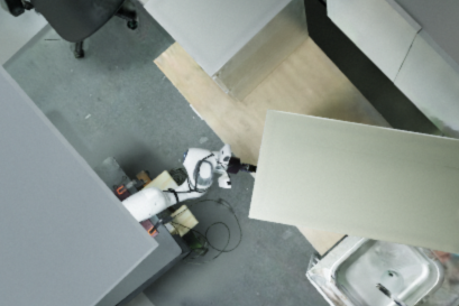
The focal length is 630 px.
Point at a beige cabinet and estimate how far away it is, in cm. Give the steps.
Pixel: (413, 204)
Edge pixels: (353, 236), (372, 125)
Size in the image = √((372 − 353)² + (236 − 125)²) = 113 px
True size ≈ 38.1 cm
Distance = focal length × true size / size in the image = 630 × 38.1 / 113 = 212.4 cm
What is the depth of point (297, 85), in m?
2.979
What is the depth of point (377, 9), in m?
1.885
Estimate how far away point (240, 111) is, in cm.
298.5
